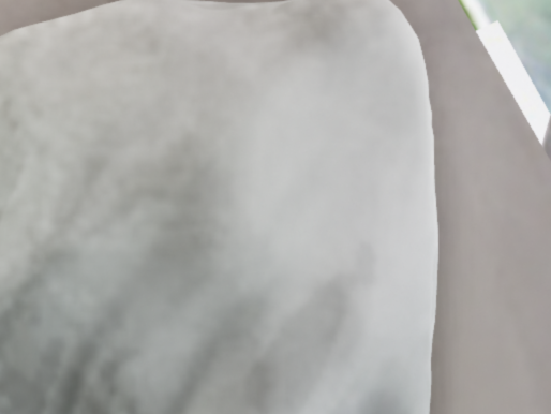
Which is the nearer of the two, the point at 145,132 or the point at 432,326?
the point at 145,132

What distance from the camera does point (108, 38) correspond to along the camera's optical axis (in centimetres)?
14.5

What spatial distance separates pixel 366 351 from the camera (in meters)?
0.138

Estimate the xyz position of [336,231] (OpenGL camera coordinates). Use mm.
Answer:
(9, -4, -142)

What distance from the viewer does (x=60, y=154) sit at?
0.436ft

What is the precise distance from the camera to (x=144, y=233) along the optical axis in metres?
0.129

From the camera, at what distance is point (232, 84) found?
14.0cm

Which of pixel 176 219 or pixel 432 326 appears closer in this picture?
pixel 176 219

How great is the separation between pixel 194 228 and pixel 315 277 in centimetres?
1.9

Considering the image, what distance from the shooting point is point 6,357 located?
0.125 meters

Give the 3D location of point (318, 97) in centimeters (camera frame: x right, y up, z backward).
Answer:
(0.6, 1.6, -14.6)

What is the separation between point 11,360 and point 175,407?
0.023 m

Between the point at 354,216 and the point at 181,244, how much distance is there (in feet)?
0.094

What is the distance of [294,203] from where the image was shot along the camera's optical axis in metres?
0.138

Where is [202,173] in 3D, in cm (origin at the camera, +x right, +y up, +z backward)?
(-1.0, 0.5, -13.3)

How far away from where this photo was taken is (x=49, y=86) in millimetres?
141

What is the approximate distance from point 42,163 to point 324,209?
41mm

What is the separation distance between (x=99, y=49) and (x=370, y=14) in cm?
4.1

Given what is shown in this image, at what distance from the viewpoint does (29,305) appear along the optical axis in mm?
125
